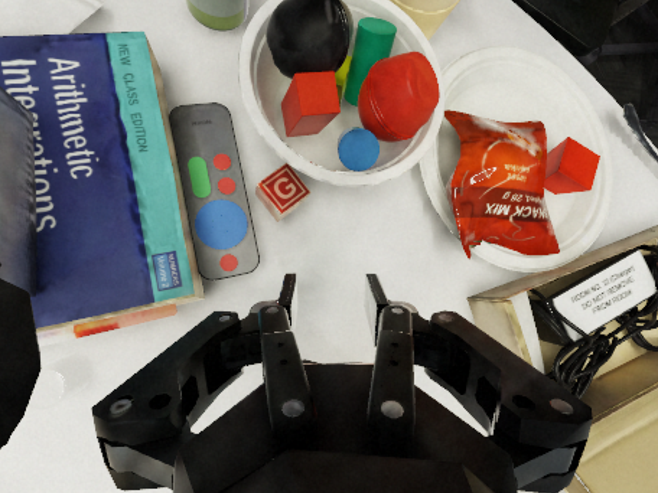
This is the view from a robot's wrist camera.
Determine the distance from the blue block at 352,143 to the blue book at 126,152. Going straight from the blue block at 352,143 to the blue book at 126,152 covers 0.150 metres.
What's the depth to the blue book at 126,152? In camera coordinates, the blue book at 126,152 has a depth of 0.212 metres.
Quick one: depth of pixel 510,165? The depth of pixel 510,165 is 0.271 metres.
